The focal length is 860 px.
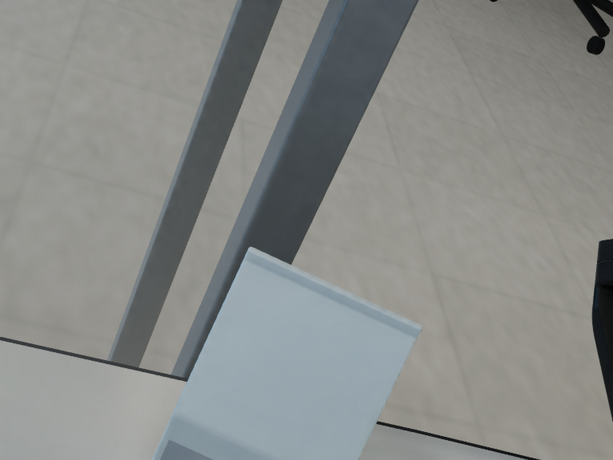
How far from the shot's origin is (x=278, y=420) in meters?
0.177

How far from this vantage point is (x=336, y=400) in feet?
0.579

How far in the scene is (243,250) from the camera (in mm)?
438

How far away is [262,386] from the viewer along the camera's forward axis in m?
0.176

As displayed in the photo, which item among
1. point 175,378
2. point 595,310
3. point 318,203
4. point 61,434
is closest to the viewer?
point 595,310

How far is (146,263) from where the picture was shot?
81.4cm

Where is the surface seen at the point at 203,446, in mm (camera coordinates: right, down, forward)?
(-21, 45, 180)

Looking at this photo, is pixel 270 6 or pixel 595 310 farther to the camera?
pixel 270 6

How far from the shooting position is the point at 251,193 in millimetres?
443

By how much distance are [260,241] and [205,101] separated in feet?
1.025

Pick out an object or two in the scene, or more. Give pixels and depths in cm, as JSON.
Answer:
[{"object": "milk carton", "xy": [262, 357], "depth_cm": 17.6}]

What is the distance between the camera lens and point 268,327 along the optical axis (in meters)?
0.175

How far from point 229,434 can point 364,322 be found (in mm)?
36

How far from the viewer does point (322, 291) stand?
17.4cm

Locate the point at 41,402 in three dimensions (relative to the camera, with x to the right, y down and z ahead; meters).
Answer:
(-0.071, 0.046, 0.233)

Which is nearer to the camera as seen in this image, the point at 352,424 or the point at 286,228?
the point at 352,424

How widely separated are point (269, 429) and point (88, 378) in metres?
0.087
